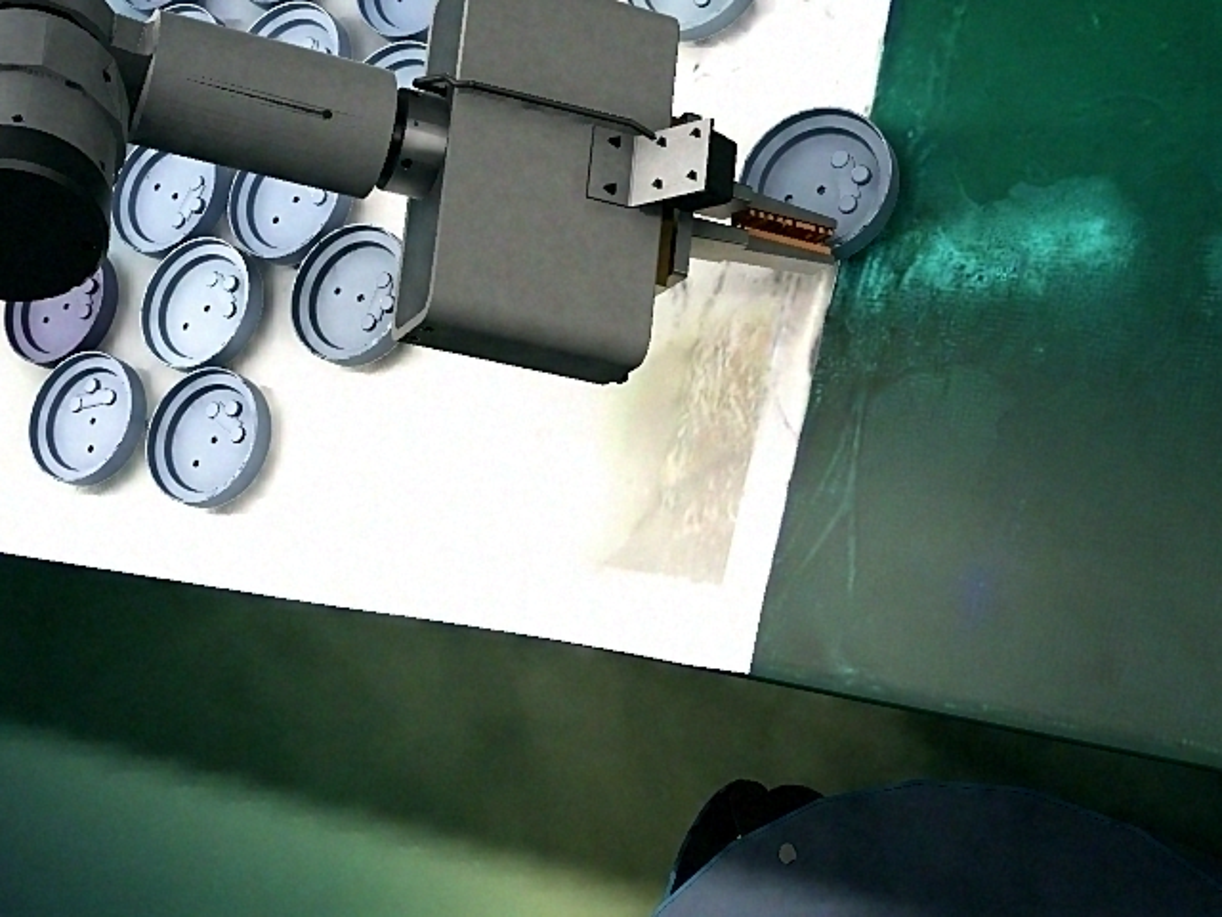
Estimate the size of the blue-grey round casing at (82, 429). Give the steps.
True size ≈ 6.5 cm
Endpoints: (57, 480), (117, 359)
Size in the image = √((117 − 57)² + (480 − 359)²) = 135 px
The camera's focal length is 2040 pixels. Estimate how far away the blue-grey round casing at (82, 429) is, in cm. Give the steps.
Depth = focal length × true size / size in the image = 2040 × 6.5 / 135 = 98.2 cm
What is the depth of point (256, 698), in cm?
183.3
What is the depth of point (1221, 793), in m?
1.42
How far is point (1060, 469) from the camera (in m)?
0.74
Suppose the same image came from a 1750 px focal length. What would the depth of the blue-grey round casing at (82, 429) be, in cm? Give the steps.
Depth = focal length × true size / size in the image = 1750 × 6.5 / 135 = 84.3 cm
